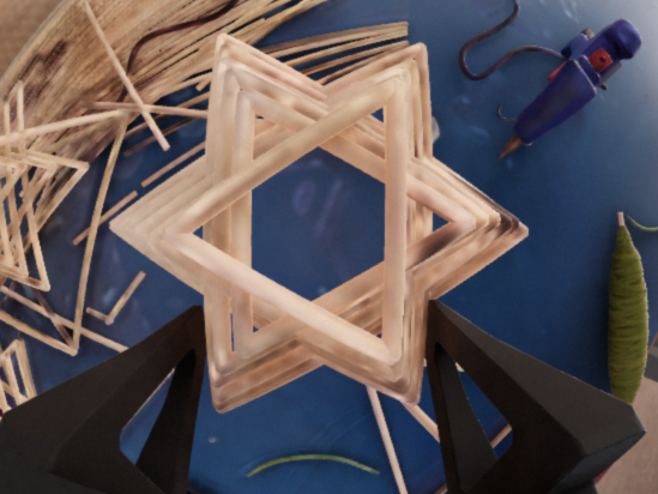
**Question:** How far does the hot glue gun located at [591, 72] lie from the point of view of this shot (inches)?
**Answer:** 5.4 in, roughly.

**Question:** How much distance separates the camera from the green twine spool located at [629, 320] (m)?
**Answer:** Depth: 0.185 m.

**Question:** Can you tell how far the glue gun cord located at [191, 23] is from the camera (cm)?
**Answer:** Somewhere near 17.9 cm.

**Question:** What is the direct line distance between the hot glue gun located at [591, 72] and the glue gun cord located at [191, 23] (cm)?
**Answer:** About 24.6 cm.

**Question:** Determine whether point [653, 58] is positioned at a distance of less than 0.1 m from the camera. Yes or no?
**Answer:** No

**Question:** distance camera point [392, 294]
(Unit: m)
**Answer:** Maybe 0.071 m.

